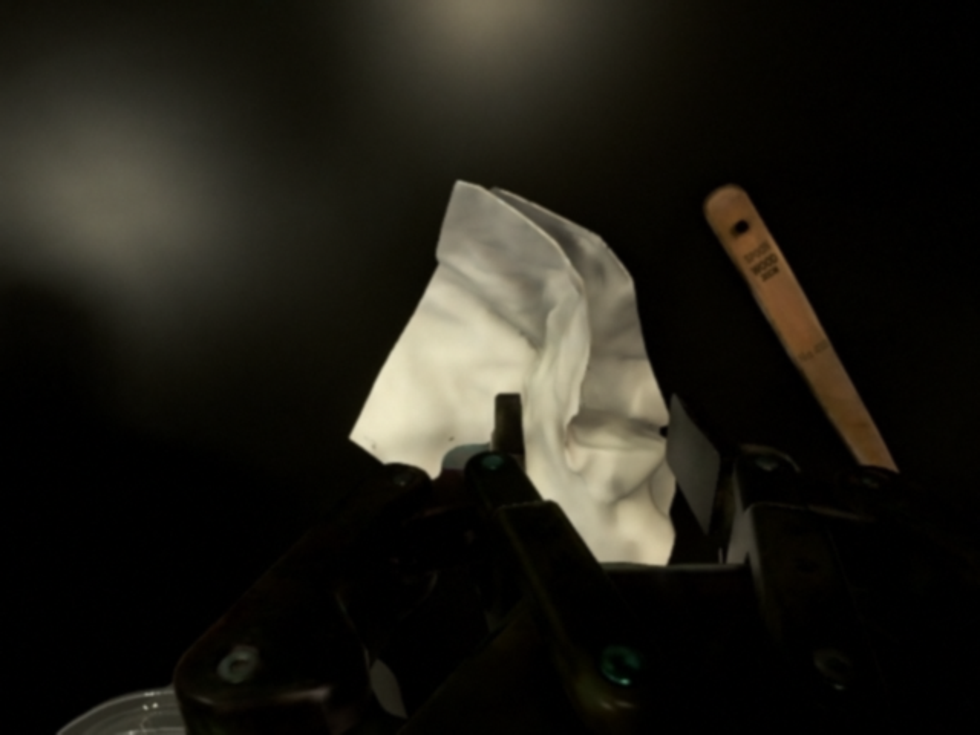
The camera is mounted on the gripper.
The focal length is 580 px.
Is the wooden spoon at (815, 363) found on the right side of the jaws from the camera's view?
yes

How much does the wrist need to advance for the fingertips to be even with the spot at (800, 75), in cm?
14.5

Relative to the hand, does the spot at (887, 19) fall on the left or right?
right

Find the gripper displacement, left-right and up-down in the camera view, that aligns it with the spot at (910, 161). Measure in cm. Count right and down as positive.
[16.8, -6.9]

sideways offset the spot at (800, 75) vs gripper
Measure in cm. Positive means right.
11.2

In the wrist camera image, does the gripper need to move up or down to point straight at the spot at (887, 19)?
up

